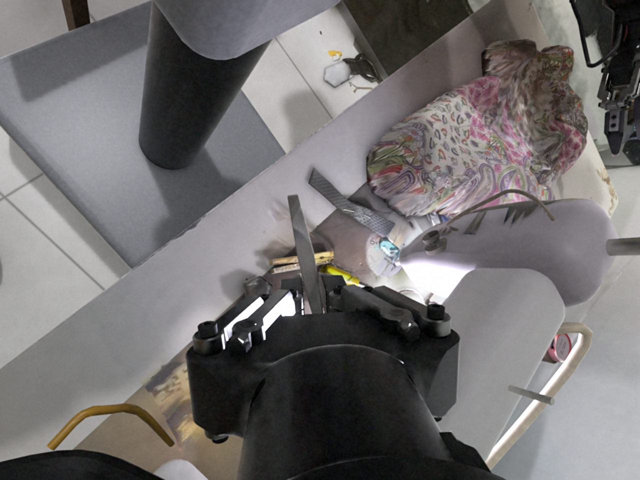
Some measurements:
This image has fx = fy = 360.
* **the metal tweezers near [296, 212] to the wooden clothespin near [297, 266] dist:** 17.4 cm.
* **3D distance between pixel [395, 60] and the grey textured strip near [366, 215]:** 113.1 cm.
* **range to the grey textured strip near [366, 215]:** 44.1 cm.
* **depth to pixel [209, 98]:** 47.4 cm.
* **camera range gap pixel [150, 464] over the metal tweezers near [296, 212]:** 9.8 cm.
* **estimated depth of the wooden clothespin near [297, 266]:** 38.6 cm.
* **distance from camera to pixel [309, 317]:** 14.1 cm.
